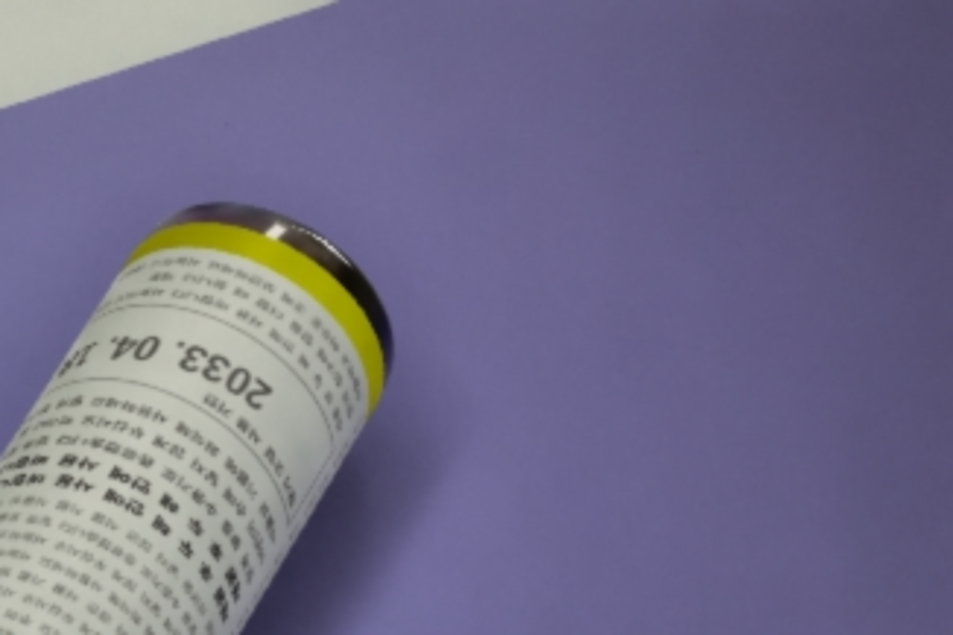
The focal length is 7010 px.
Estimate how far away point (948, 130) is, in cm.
61.7
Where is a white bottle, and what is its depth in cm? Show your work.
Location: (235, 457)
Opposite edges: (3, 453), (253, 611)
Apparent size = sqrt((253 - 3)^2 + (611 - 453)^2) = 296 px
Physical size ≈ 2.4 cm
Distance = focal length * physical size / apparent size = 7010 * 2.4 / 296 = 56.8 cm
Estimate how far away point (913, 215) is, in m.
0.610
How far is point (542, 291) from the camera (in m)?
0.603
